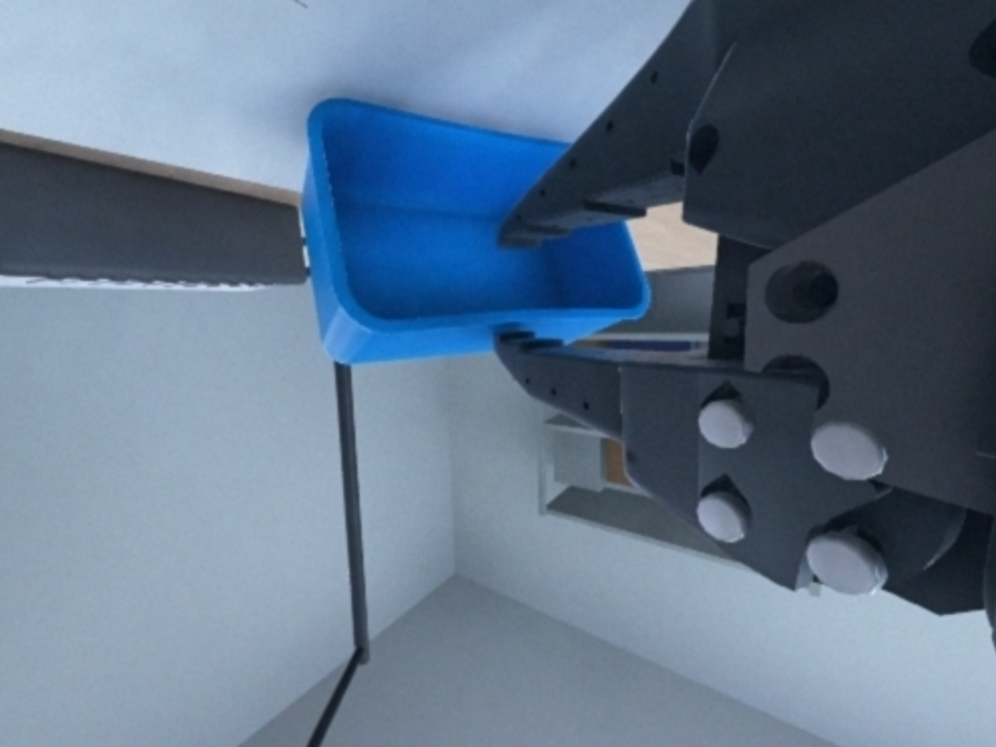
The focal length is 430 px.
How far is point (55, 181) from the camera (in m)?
0.146
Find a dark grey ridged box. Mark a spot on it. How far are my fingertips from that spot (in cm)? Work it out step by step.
Where the fingertips would meet: at (501, 311), depth: about 11.9 cm
Dark grey ridged box: at (23, 207), depth: about 14.0 cm
Ahead = object depth - fingertip depth = 14.0 - 11.9 = 2.1 cm
Right of the fingertips: about -15.4 cm
Down from the fingertips: about -3.7 cm
Distance = sqrt(ahead^2 + right^2 + down^2) = sqrt(2.1^2 + (-15.4)^2 + (-3.7)^2) = 16.0 cm
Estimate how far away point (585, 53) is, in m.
0.093
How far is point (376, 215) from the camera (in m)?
0.140
